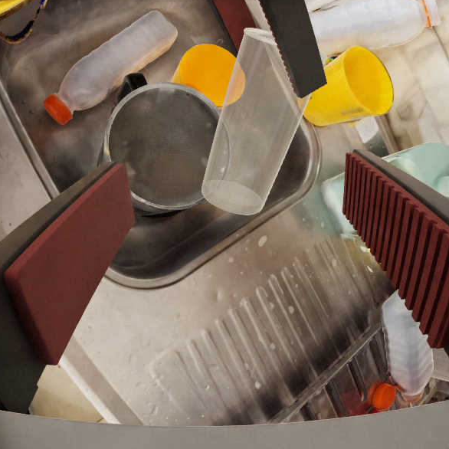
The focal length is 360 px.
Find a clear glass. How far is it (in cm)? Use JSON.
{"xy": [261, 113], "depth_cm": 21.3}
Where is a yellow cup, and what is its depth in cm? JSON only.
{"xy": [352, 96], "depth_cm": 35.7}
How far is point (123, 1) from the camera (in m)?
0.40
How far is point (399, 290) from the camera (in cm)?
7.5
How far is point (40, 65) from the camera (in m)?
0.40
